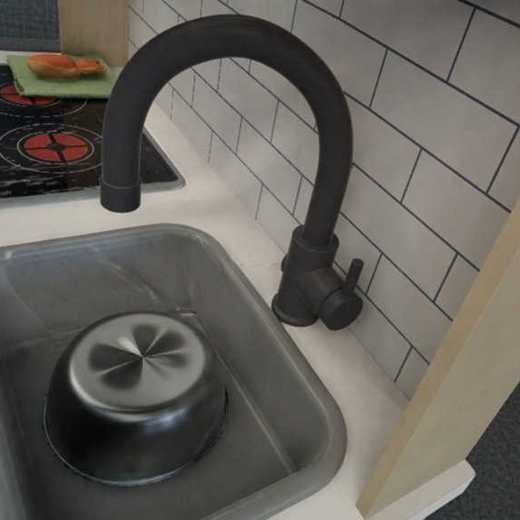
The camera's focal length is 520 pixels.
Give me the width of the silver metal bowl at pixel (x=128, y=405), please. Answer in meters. 0.110 m
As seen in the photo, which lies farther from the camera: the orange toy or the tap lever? The orange toy
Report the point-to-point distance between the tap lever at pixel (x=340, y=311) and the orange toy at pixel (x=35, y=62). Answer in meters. 0.446 m
